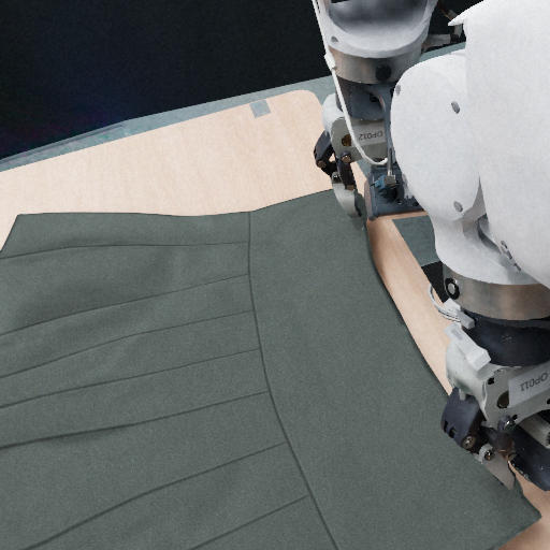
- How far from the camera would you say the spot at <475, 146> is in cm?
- Estimated at 23.3 centimetres.
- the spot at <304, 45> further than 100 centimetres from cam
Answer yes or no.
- Yes
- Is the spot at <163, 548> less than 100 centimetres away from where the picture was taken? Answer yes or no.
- Yes
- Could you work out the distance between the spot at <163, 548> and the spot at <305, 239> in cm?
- Somewhere around 31.4 centimetres.
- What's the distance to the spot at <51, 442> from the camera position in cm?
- The spot at <51, 442> sits about 53.1 centimetres away.
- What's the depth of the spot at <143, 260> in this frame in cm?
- I'd say 66.0 centimetres.
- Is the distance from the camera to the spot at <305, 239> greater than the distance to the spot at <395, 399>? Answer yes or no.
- Yes
